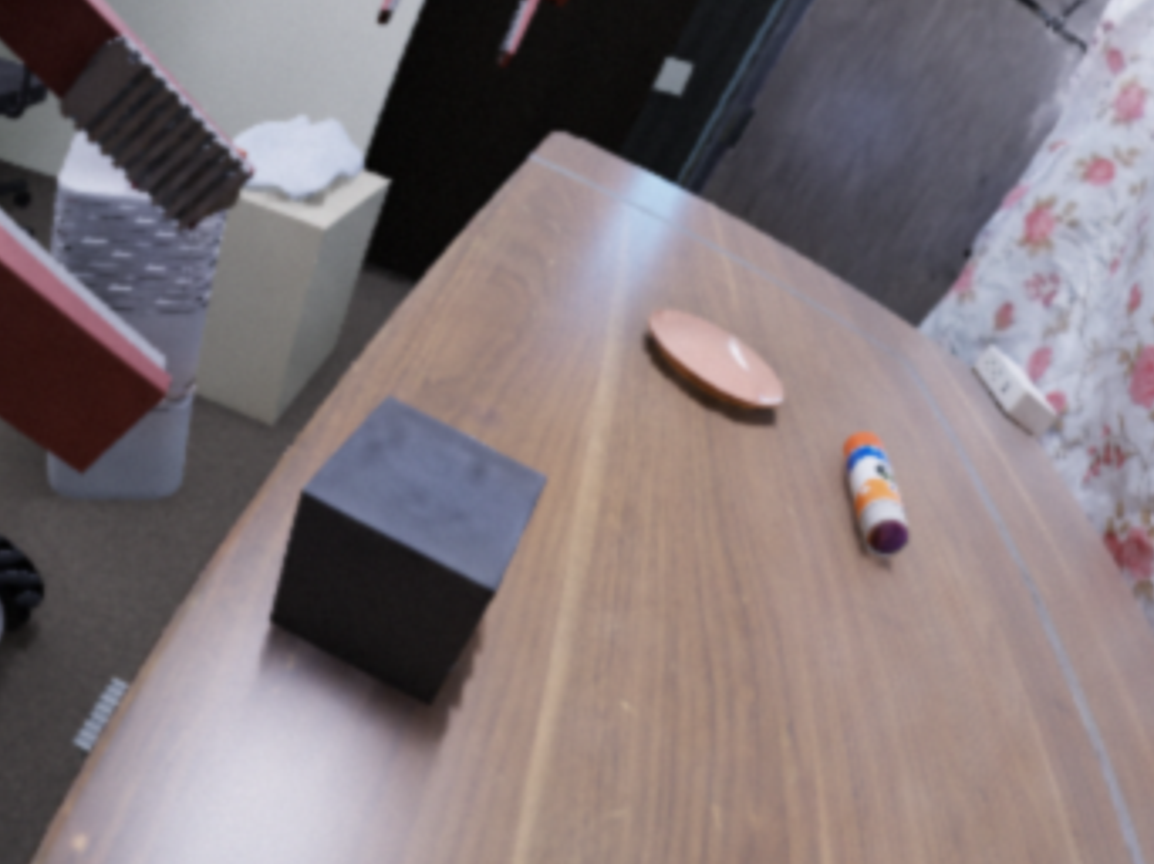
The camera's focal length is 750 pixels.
Compared to 2 cm, is the dark gray block wider?
a: No b: Yes
=> b
Please report the distance between the lens and the dark gray block.
a: 18 cm b: 35 cm
=> a
The pink disc is how far from the camera?
a: 169 cm b: 48 cm c: 90 cm
=> b
